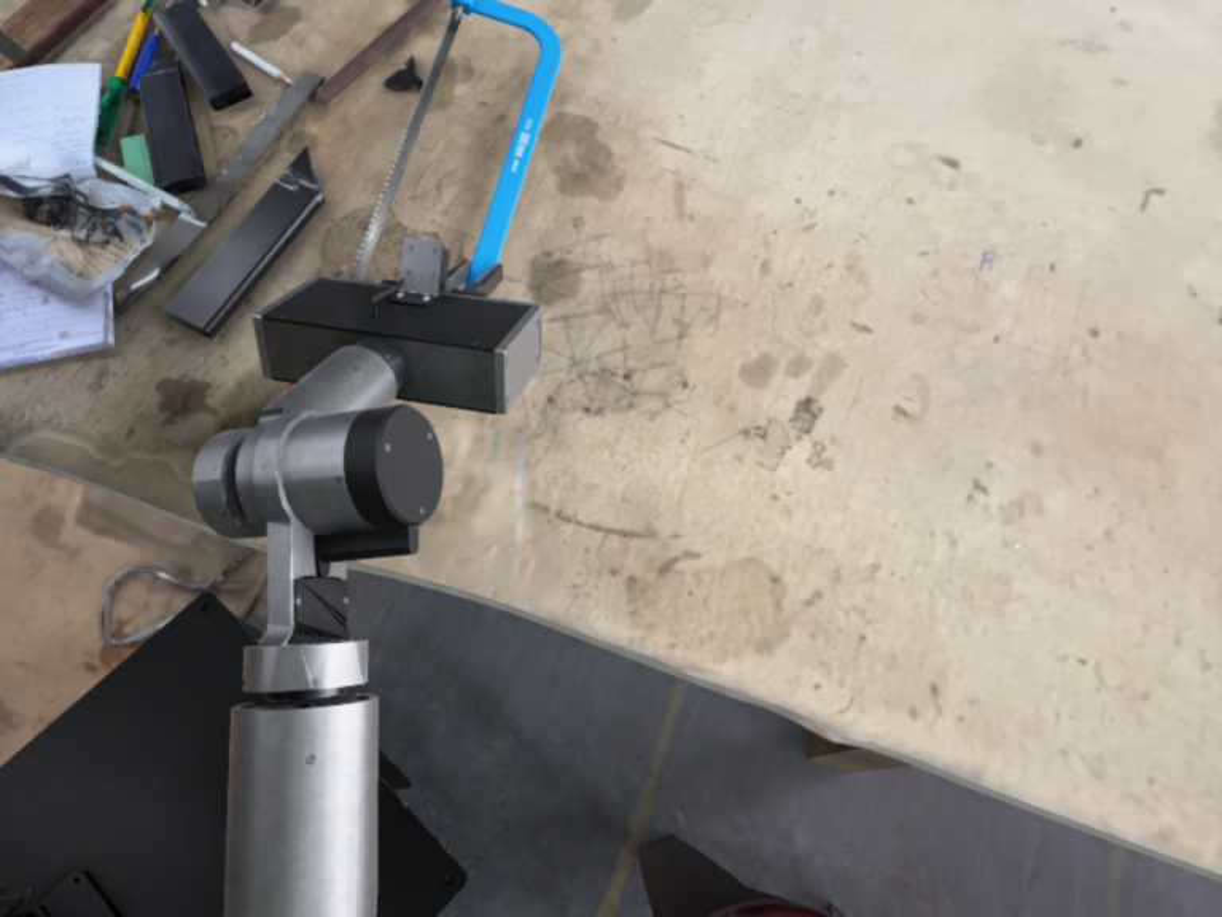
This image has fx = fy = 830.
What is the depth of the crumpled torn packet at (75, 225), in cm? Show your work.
Actual size ≈ 9.3 cm
Opposite edges: (65, 294), (82, 180)
Size in pixels = √((82 − 65)² + (294 − 180)²) = 115 px
Distance = focal length × actual size / size in pixels = 830 × 9.3 / 115 = 67.1 cm
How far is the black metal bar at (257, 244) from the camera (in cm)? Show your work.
Actual size ≈ 17.6 cm
Opposite edges: (186, 327), (317, 175)
Size in pixels = √((317 − 186)² + (327 − 175)²) = 201 px
Distance = focal length × actual size / size in pixels = 830 × 17.6 / 201 = 72.7 cm
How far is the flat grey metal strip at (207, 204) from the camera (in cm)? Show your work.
Actual size ≈ 29.1 cm
Opposite edges: (117, 311), (319, 74)
Size in pixels = √((319 − 117)² + (311 − 74)²) = 311 px
Distance = focal length × actual size / size in pixels = 830 × 29.1 / 311 = 77.7 cm
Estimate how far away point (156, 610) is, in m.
1.398
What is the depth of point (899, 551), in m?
0.629
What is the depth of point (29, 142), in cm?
72.1
